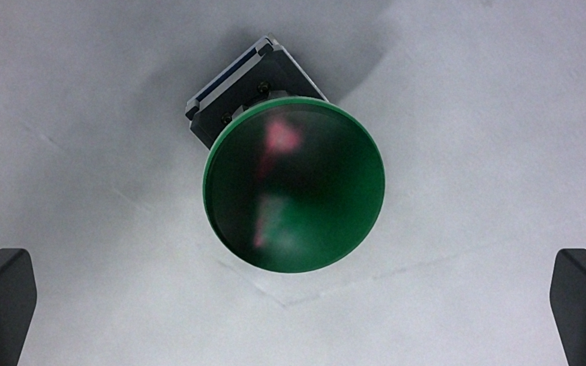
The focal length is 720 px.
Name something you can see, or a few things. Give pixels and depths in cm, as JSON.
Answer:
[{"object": "green button", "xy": [281, 135], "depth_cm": 14.4}]

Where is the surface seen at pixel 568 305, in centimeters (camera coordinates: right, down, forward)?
(4.2, 1.9, 11.0)

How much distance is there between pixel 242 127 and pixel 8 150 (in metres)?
0.110

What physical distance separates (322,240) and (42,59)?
113 mm

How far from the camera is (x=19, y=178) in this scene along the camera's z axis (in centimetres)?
22.5

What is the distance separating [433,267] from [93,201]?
0.118m

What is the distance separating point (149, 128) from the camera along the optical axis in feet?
0.737

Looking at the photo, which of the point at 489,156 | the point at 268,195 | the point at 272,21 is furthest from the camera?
the point at 489,156

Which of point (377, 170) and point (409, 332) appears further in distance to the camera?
point (409, 332)

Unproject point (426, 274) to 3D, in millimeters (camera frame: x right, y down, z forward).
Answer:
(47, 32, 253)

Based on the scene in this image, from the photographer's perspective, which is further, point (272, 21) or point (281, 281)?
point (281, 281)

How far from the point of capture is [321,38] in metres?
0.222

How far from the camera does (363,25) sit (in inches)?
8.73

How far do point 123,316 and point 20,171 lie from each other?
0.060 metres

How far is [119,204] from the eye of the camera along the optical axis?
0.231 metres

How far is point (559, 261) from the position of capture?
0.114 m

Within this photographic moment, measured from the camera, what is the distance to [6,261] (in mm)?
108

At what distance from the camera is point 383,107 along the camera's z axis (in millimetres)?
231
